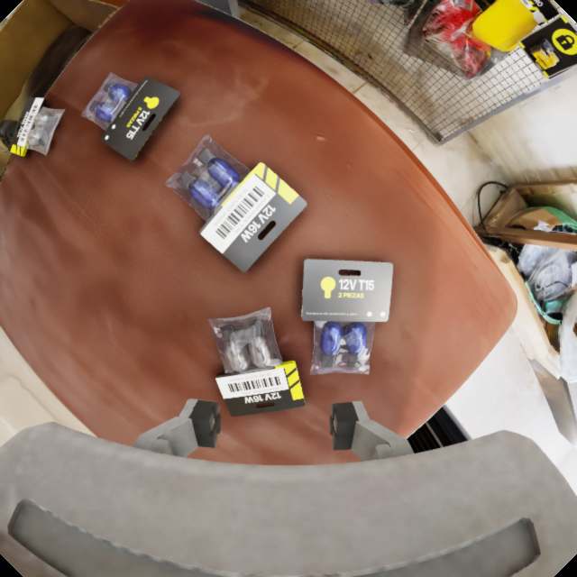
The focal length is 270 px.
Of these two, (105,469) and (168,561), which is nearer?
(168,561)

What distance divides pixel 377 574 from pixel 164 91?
0.250 metres

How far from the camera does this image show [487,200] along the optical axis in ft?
3.153

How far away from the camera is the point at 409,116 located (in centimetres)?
89.3

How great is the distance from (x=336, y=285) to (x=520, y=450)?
0.442 ft

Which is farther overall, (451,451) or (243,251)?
(243,251)

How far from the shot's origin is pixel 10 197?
15.6 centimetres

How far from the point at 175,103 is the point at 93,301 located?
0.539ft

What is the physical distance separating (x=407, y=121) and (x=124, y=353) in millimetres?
1206

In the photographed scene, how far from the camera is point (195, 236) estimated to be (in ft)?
0.555

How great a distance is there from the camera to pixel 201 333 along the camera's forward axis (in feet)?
0.601

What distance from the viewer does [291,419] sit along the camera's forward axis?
199mm

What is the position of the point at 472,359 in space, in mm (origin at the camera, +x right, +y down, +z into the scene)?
(159, 61, 190)

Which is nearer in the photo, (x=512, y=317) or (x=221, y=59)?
(x=221, y=59)

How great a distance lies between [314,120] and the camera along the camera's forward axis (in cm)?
15.3

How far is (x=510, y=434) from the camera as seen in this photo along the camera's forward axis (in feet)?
0.218

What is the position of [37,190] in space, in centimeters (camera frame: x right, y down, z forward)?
(-22.7, -8.8, 15.7)
